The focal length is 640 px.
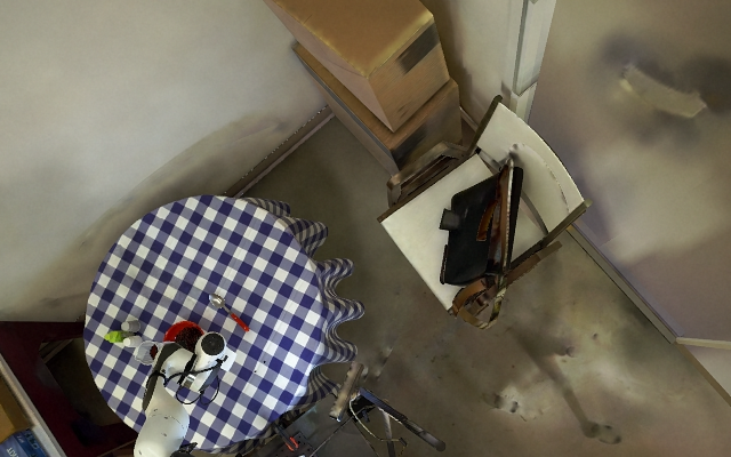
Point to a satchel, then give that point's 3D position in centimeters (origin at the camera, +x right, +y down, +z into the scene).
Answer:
[474,211], at (38.8, -5.9, 228.4)

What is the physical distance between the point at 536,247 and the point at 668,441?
1.086m

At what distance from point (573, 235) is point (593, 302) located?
0.299 m

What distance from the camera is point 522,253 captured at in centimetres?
233.4

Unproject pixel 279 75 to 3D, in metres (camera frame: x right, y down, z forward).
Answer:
(-0.340, -0.601, 2.534)

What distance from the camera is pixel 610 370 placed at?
2.745m

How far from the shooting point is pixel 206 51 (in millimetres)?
2106

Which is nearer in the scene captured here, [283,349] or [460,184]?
[283,349]

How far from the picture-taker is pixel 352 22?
5.827 ft

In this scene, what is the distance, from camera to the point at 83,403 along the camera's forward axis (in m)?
3.162

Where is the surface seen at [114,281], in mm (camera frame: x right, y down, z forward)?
(-939, 199, 2406)

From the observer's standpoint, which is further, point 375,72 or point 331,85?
point 331,85

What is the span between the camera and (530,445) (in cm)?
276.1

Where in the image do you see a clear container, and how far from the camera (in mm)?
[145, 346], 2297 mm

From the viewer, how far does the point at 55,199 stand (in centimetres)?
221.1

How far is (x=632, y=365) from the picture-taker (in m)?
2.733

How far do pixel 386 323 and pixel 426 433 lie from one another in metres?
1.067

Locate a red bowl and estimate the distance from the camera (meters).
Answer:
(181, 325), 2.294 meters

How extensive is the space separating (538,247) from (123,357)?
1.568m

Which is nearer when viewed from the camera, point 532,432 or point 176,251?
point 176,251
